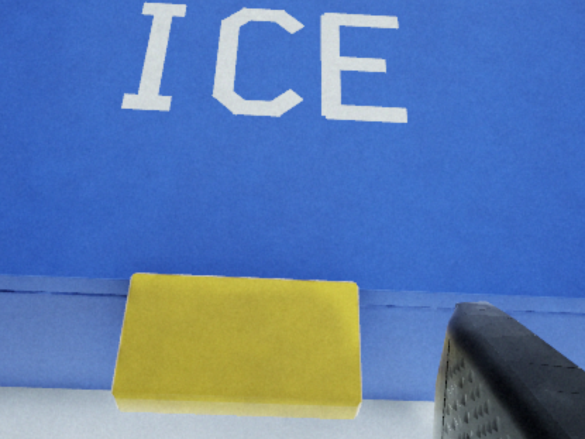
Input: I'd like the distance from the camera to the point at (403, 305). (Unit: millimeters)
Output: 134
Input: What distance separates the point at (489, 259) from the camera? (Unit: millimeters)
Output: 135
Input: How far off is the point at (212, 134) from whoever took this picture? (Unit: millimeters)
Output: 149
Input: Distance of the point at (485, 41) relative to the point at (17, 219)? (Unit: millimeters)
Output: 110
